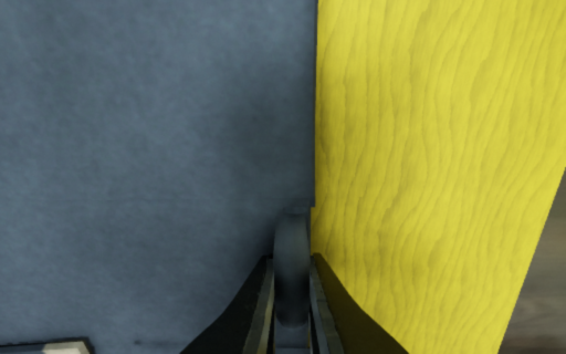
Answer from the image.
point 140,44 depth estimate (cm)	8
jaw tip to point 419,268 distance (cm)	5
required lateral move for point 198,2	left
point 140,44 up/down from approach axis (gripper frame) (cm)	up: 8
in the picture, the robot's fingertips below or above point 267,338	above
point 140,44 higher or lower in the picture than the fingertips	higher
